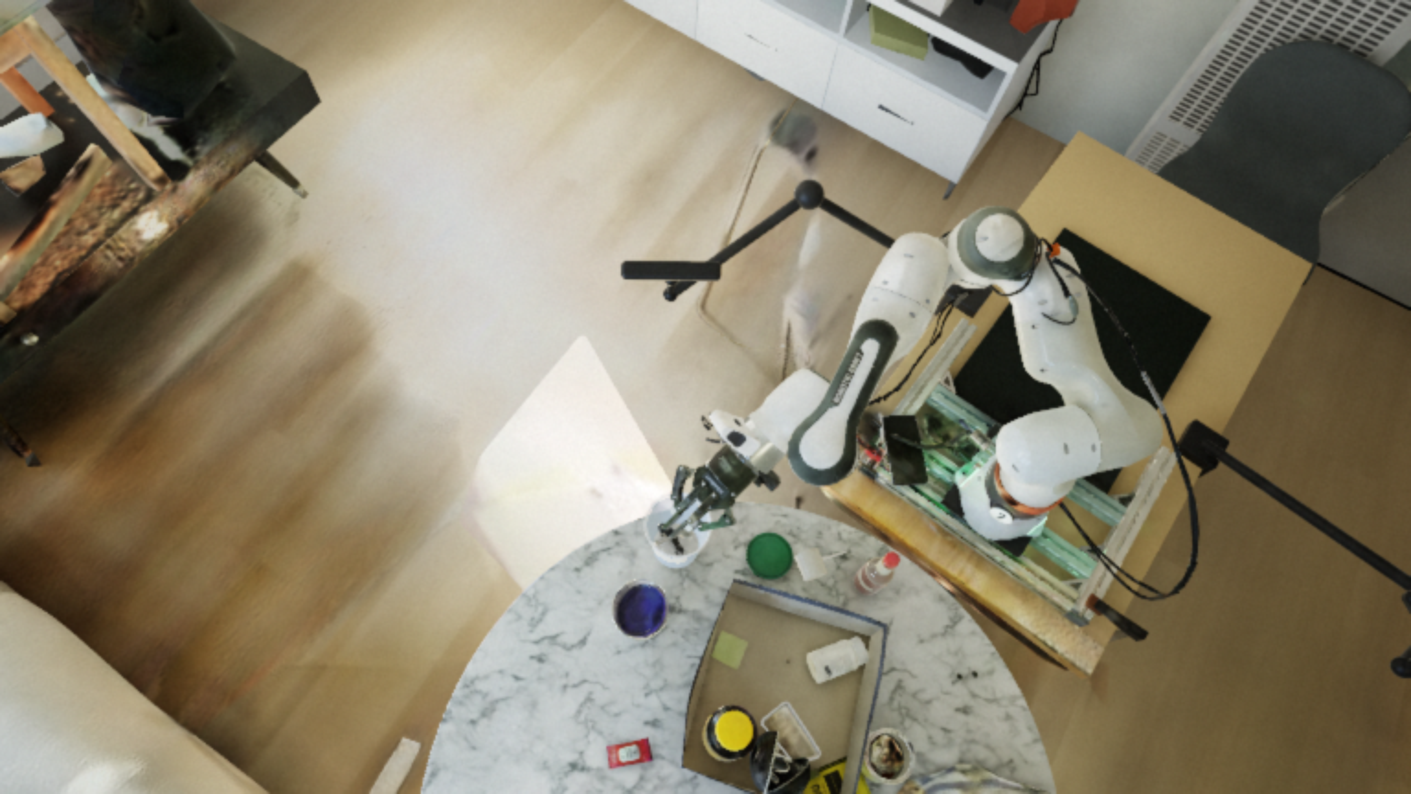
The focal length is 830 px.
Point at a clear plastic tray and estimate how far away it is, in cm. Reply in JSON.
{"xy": [792, 741], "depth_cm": 139.0}
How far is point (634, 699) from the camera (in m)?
1.41
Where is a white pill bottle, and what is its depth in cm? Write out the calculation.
Position in the image: (849, 651)
Opposite edges: (810, 669), (865, 648)
Apparent span = √((865 − 810)² + (669 − 648)²) = 59 px
Physical span ≈ 10.1 cm
Depth = focal length × physical span / apparent span = 830 × 10.1 / 59 = 142.1 cm
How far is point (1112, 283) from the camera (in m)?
1.84
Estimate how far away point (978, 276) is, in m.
1.24
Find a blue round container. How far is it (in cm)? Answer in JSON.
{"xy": [634, 620], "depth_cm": 136.0}
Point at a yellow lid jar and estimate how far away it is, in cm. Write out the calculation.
Position in the image: (735, 754)
Opposite edges: (712, 715), (749, 752)
Apparent span = √((749 − 712)² + (752 − 715)²) = 52 px
Physical span ≈ 7.8 cm
Depth = focal length × physical span / apparent span = 830 × 7.8 / 52 = 124.5 cm
